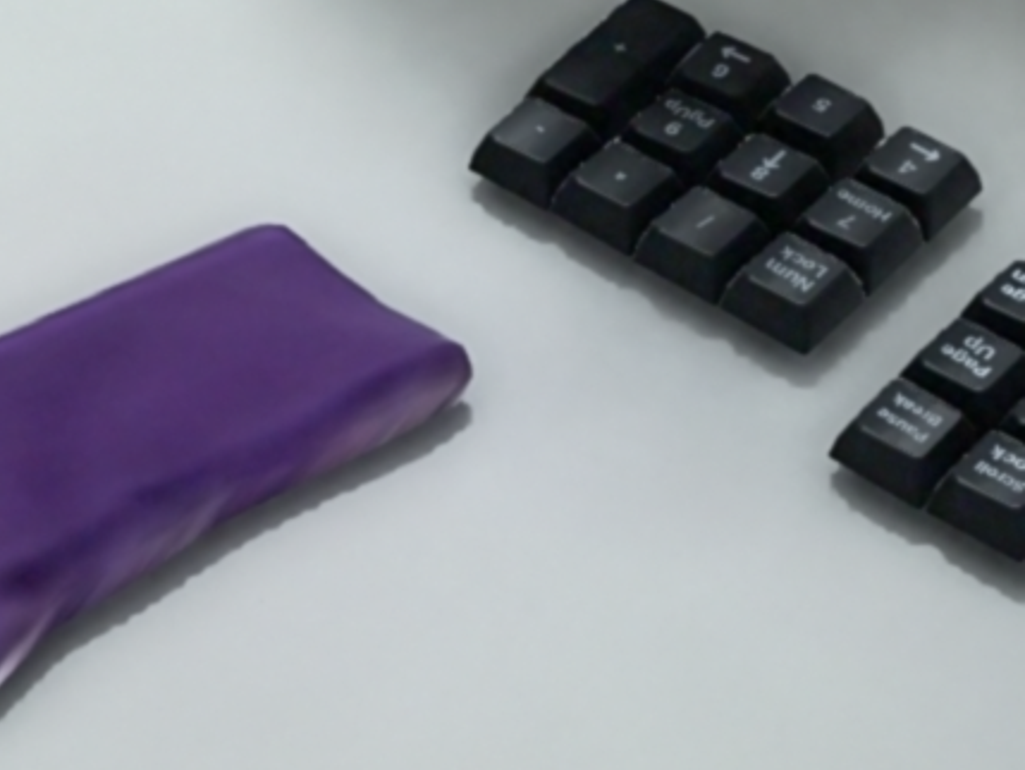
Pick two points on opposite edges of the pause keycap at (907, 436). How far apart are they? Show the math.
Actual span: about 1.7 cm
Edges: (879, 486), (931, 397)
Span in pixels = sqrt((931 - 879)^2 + (486 - 397)^2) = 103 px
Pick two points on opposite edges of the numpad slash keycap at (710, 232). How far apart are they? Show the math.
Actual span: about 1.7 cm
Edges: (680, 286), (728, 201)
Span in pixels = sqrt((728 - 680)^2 + (286 - 201)^2) = 98 px
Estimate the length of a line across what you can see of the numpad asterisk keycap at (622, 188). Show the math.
Actual span: about 1.7 cm
Edges: (594, 236), (642, 155)
Span in pixels = sqrt((642 - 594)^2 + (236 - 155)^2) = 94 px
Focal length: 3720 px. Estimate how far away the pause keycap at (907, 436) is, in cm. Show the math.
Distance from the camera = focal length * actual span / span in pixels = 3720 * 1.7 / 103 = 61.4 cm
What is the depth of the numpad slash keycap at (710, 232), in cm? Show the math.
Distance from the camera = focal length * actual span / span in pixels = 3720 * 1.7 / 98 = 64.5 cm
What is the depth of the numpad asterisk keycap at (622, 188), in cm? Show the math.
Distance from the camera = focal length * actual span / span in pixels = 3720 * 1.7 / 94 = 67.3 cm
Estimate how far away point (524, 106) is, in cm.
66.0
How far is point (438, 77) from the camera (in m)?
0.685
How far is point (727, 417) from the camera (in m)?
0.617
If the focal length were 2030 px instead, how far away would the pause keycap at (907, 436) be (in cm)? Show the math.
Distance from the camera = focal length * actual span / span in pixels = 2030 * 1.7 / 103 = 33.5 cm
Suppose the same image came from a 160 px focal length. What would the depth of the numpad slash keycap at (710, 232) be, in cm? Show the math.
Distance from the camera = focal length * actual span / span in pixels = 160 * 1.7 / 98 = 2.8 cm
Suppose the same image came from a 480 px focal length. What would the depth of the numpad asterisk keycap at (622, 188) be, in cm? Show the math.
Distance from the camera = focal length * actual span / span in pixels = 480 * 1.7 / 94 = 8.7 cm
